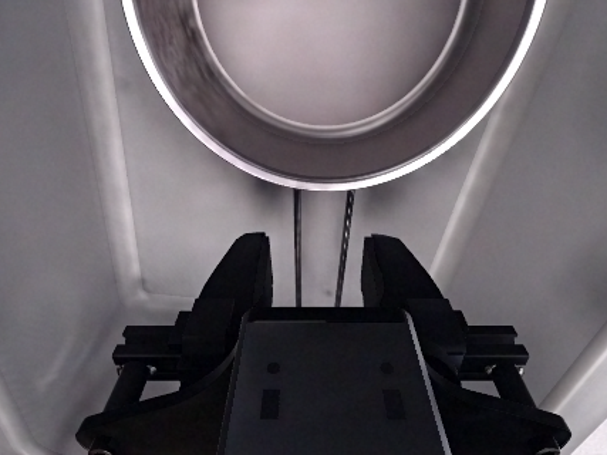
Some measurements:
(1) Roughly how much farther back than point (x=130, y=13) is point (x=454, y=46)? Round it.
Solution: It's 3 cm deeper.
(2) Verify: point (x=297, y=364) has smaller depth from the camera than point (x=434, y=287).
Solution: Yes
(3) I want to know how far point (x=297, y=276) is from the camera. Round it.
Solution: Point (x=297, y=276) sits about 14 cm away.
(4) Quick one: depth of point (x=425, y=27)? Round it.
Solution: Point (x=425, y=27) sits about 12 cm away.
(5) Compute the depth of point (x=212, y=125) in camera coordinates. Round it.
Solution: Its depth is about 11 cm.
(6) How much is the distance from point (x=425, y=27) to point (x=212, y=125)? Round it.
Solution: Close to 7 cm.
